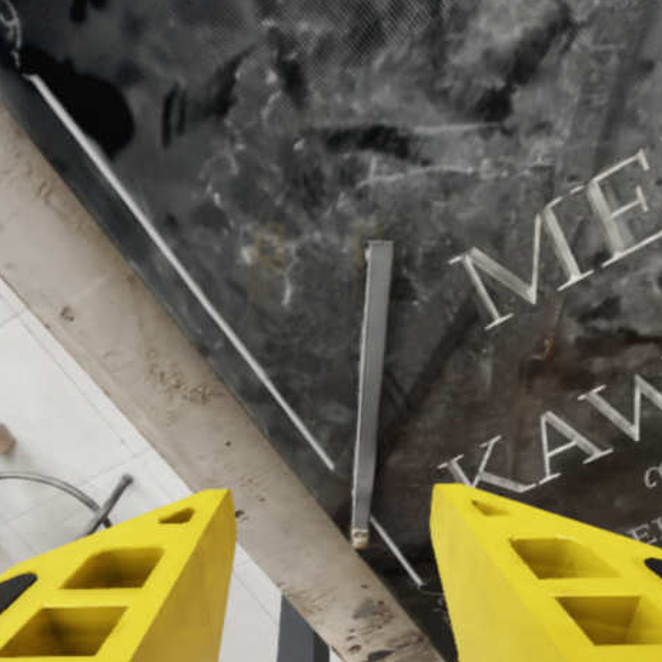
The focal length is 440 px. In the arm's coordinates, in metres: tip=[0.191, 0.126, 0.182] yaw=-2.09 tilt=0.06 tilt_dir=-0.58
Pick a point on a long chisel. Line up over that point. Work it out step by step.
Long chisel: pixel (370, 401)
Going straight down, the gripper lands at: (324, 343)
Error right in the picture: about 0.017 m
Error up in the picture: about -0.025 m
Picture right, in the arm's axes = (cos(yaw), sin(yaw)) = (cos(-2.09), sin(-2.09)) = (-0.496, -0.868)
Picture up, in the arm's axes = (-sin(yaw), cos(yaw)) = (0.868, -0.496)
Move = error right * picture right + error up * picture up = 0.017 * (-0.496, -0.868) + (-0.025) * (0.868, -0.496) = (-0.030, -0.002) m
Goal = tip + move = (0.191, 0.126) + (-0.030, -0.002) = (0.161, 0.124) m
Length of the move = sqrt((-0.030)^2 + (-0.002)^2) = 0.030 m
Lined up before the move (within 0.02 m)? 0.030 >= 0.02, so no
